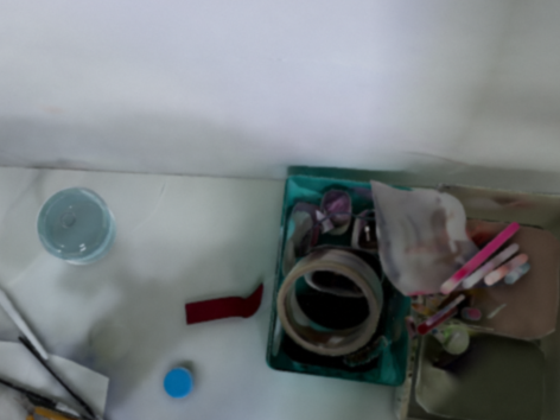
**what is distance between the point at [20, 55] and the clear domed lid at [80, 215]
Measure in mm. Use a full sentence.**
The straight-line distance between the point at [20, 55] and the clear domed lid at [80, 215] is 235 mm.

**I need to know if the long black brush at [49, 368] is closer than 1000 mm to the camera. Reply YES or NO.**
YES

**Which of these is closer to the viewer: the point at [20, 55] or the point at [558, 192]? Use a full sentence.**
When the point at [20, 55] and the point at [558, 192] are compared by distance to the camera, the closer is the point at [20, 55].

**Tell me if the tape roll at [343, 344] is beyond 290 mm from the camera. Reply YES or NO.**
YES

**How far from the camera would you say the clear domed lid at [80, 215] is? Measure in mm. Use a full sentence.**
In this image, the depth of the clear domed lid at [80, 215] is roughly 682 mm.

